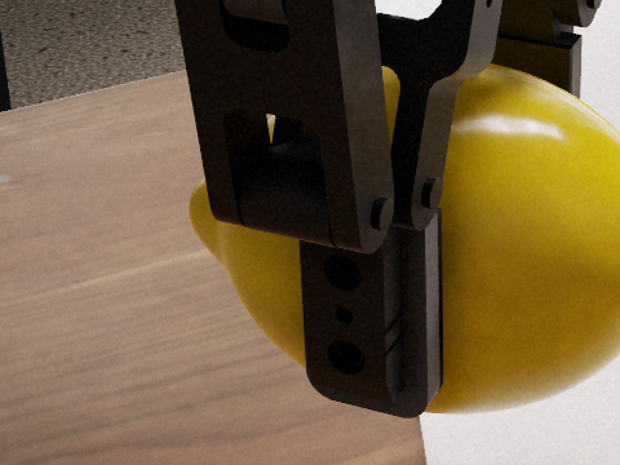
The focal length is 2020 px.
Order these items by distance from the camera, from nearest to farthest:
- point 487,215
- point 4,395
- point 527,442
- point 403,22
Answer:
point 403,22 → point 487,215 → point 527,442 → point 4,395

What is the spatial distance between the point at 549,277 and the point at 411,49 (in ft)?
0.16

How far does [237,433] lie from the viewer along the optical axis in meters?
0.49

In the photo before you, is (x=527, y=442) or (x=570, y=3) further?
(x=527, y=442)

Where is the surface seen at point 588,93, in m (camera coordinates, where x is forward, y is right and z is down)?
(0.632, 0.087, -0.044)

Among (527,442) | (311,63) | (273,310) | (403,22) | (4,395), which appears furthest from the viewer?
(4,395)

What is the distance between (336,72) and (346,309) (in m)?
0.06

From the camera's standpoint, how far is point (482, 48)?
0.30m

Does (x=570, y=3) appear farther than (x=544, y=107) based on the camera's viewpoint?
Yes

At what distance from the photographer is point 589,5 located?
0.36m

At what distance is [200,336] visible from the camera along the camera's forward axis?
0.53 meters

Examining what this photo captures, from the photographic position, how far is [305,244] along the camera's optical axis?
31.4 cm

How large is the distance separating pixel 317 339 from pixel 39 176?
0.978 feet

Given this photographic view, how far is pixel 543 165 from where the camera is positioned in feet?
1.07

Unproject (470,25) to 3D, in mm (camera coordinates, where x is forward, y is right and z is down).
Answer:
(294, 23, -30)

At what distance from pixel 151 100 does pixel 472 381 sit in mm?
329

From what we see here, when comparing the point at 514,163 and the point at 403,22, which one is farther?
the point at 514,163

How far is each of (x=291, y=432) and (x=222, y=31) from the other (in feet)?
0.75

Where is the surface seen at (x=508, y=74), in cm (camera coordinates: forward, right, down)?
(34.3, 3.4, -2.7)

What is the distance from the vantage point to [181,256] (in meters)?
0.56

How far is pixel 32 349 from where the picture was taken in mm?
526

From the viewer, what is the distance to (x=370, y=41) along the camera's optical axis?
274mm
